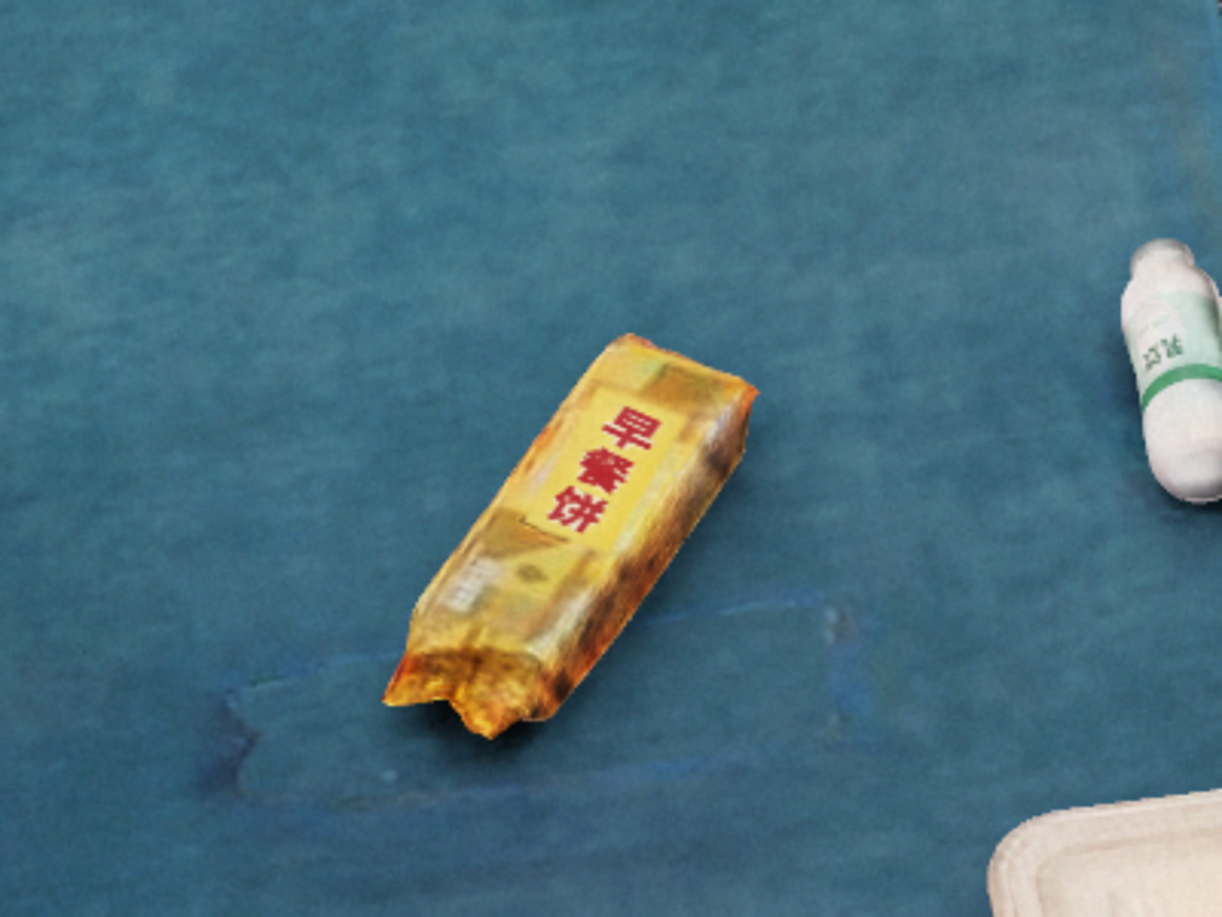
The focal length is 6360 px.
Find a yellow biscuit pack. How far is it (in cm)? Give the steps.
Position in the image: (691, 417)
Opposite edges: (499, 492), (643, 598)
Span in pixels = sqrt((643 - 499)^2 + (598 - 492)^2) = 179 px
True span ≈ 6.7 cm
Distance from the camera = focal length * true span / span in pixels = 6360 * 6.7 / 179 = 238.1 cm
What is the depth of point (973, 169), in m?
2.556
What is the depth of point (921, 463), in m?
2.435
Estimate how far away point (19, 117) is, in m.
2.628
